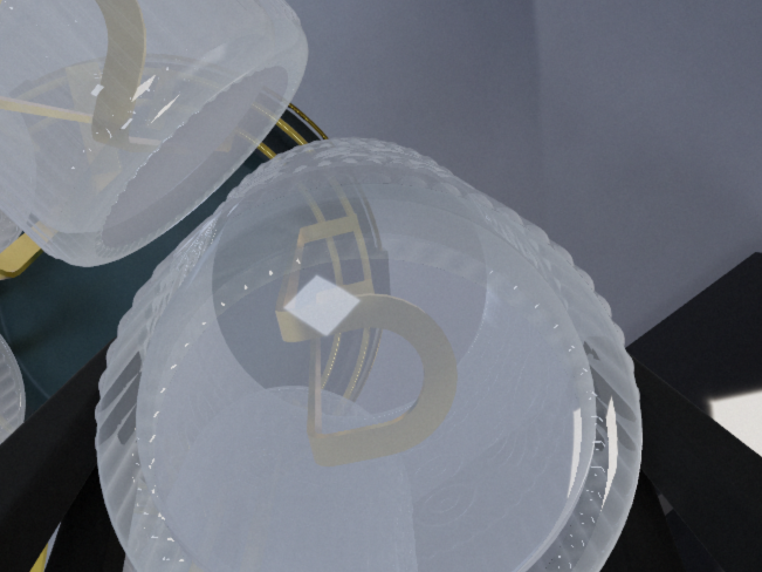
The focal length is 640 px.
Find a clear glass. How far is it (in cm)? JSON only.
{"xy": [274, 379], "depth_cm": 7.8}
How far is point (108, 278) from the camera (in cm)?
27.7
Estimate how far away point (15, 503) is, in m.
0.065
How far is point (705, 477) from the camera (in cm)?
7.1
